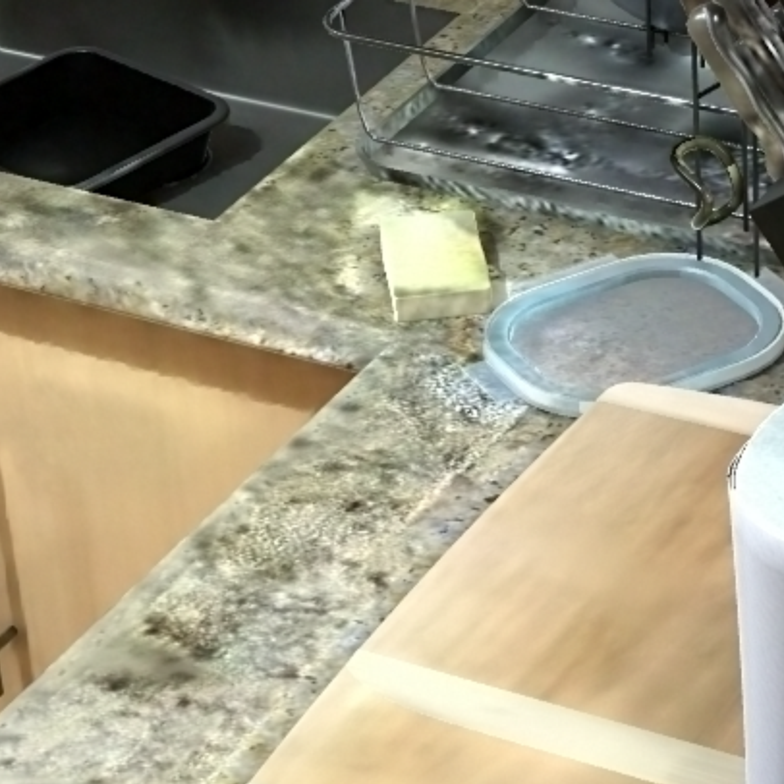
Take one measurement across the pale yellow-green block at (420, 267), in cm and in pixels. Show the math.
True span ≈ 6.6 cm
Opposite edges: (386, 271), (484, 260)
Span in pixels = √((484 − 386)² + (271 − 260)²) = 99 px
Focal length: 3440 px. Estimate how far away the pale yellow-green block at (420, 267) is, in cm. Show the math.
Depth = focal length × true span / span in pixels = 3440 × 6.6 / 99 = 229.3 cm
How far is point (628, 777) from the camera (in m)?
1.798
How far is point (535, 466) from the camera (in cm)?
205.4
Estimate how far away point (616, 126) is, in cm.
246.5
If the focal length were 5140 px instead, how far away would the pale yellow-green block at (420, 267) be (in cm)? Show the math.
Depth = focal length × true span / span in pixels = 5140 × 6.6 / 99 = 342.7 cm
